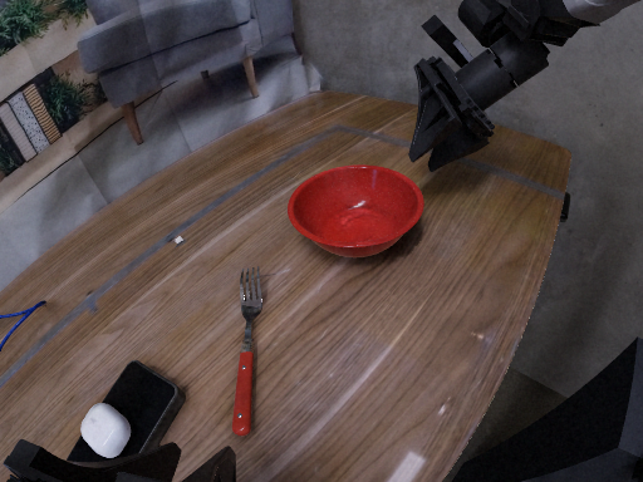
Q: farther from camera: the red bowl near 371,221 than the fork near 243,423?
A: Yep
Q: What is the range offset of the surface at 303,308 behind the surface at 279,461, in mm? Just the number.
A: 117
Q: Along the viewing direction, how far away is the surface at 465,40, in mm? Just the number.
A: 554
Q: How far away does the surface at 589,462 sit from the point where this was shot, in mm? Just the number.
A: 192
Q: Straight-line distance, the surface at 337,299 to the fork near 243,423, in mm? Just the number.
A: 162
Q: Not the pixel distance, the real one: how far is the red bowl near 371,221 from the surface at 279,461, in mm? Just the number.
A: 306
